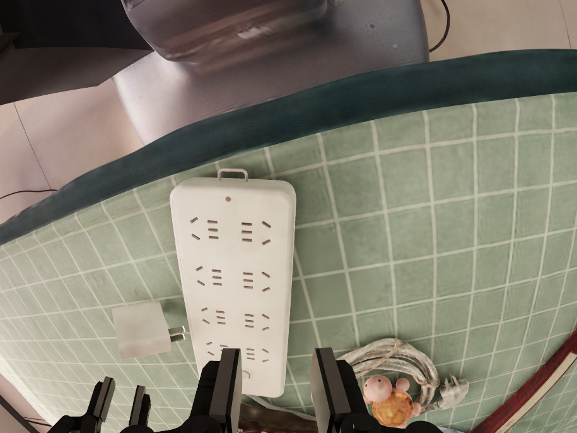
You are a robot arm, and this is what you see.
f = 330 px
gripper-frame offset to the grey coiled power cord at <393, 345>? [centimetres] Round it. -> Right by 12 cm; down by 10 cm; forward by 15 cm
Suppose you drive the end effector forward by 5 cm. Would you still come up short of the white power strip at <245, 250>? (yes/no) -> Yes
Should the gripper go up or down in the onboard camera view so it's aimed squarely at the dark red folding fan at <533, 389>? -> Down
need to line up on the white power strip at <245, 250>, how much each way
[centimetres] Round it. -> Left by 2 cm; up by 0 cm
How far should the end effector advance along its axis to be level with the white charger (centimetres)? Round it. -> 15 cm
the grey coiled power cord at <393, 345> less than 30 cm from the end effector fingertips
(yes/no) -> Yes
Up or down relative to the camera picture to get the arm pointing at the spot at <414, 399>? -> Down
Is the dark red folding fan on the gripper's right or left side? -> Right
